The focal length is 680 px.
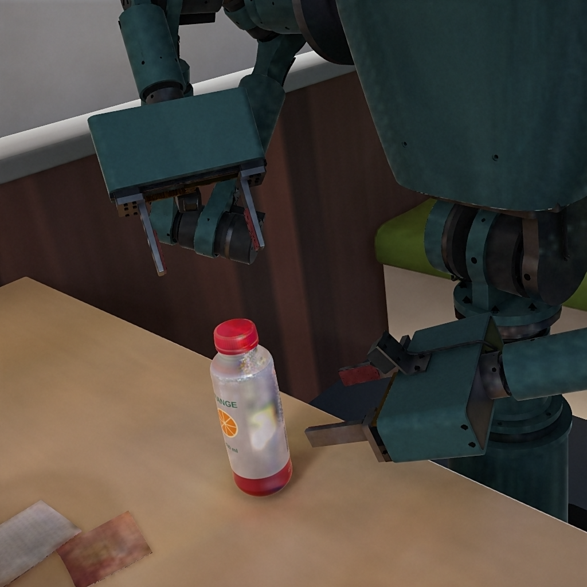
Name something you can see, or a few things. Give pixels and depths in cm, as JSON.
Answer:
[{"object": "bottle", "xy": [254, 434], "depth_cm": 65.4}, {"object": "light grey square", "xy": [20, 555], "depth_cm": 67.2}, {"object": "reddish-brown square", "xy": [116, 553], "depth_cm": 65.8}]

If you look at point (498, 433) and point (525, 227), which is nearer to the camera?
point (525, 227)

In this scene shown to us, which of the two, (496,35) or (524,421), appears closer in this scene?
(496,35)

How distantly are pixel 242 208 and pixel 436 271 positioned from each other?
3.920 ft

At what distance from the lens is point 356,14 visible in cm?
69.0

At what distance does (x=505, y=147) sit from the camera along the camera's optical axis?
0.625 meters

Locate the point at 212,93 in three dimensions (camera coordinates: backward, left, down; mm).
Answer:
(-657, 77, -192)

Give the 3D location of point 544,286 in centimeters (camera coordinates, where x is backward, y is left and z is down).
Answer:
(-72.2, -26.5, -0.8)

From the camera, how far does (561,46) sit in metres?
0.547

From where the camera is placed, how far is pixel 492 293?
77.9 centimetres

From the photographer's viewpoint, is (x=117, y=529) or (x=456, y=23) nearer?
(x=456, y=23)

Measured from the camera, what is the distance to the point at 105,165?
0.626 meters

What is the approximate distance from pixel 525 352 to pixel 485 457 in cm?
35.9

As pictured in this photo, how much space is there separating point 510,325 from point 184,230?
40.6 cm

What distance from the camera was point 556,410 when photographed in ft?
2.757

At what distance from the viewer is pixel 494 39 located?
0.579 meters

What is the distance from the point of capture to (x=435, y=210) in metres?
0.806

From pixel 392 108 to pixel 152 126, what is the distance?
0.248 m
